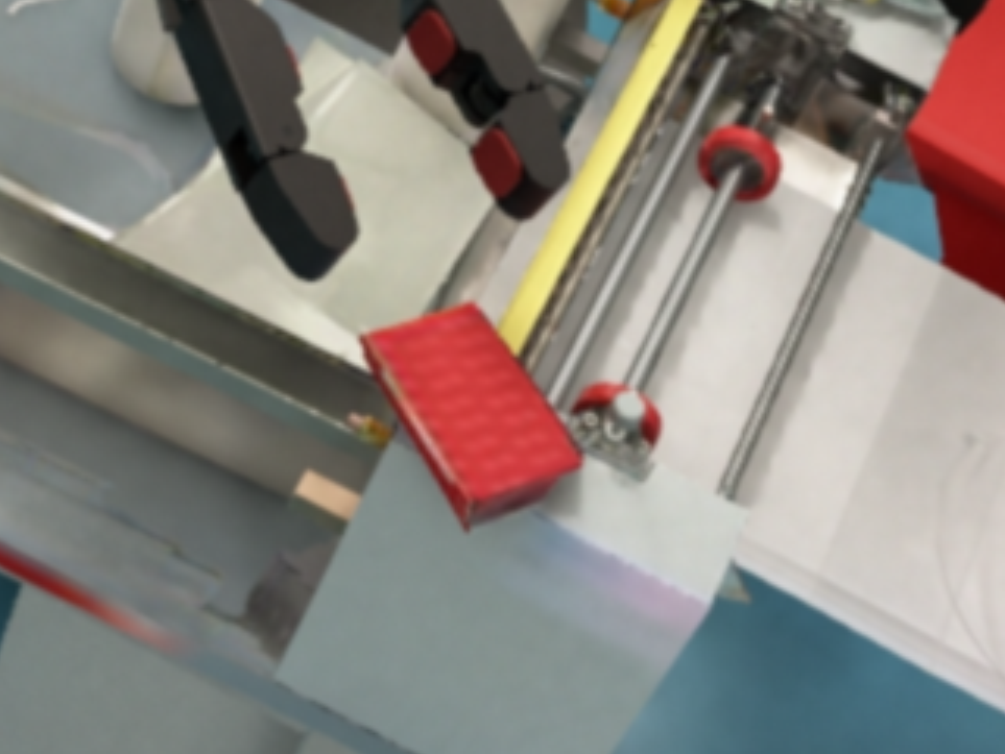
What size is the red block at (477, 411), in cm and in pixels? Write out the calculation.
Actual span ≈ 11.7 cm
Opposite edges: (422, 316), (533, 506)
Span in pixels = √((533 - 422)² + (506 - 316)²) = 220 px
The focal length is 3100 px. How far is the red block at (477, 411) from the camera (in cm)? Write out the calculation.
Distance = focal length · actual span / span in pixels = 3100 · 11.7 / 220 = 164.9 cm
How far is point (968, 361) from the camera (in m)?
1.857
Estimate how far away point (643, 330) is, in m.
1.785
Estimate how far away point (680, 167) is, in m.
1.832
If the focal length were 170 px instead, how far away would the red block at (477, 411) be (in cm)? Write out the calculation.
Distance = focal length · actual span / span in pixels = 170 · 11.7 / 220 = 9.0 cm
